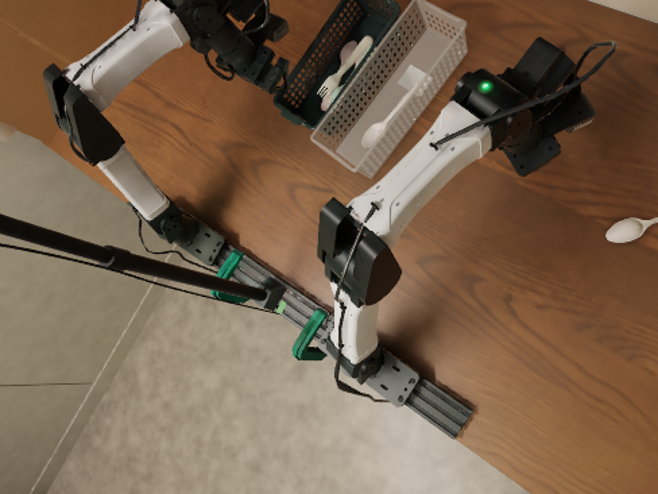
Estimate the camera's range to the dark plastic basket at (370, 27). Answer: ~122 centimeters.
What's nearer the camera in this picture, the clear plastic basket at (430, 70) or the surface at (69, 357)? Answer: The clear plastic basket at (430, 70).
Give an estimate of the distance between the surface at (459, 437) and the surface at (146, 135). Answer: ~100 centimeters.
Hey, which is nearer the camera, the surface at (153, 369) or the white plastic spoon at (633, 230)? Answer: The white plastic spoon at (633, 230).
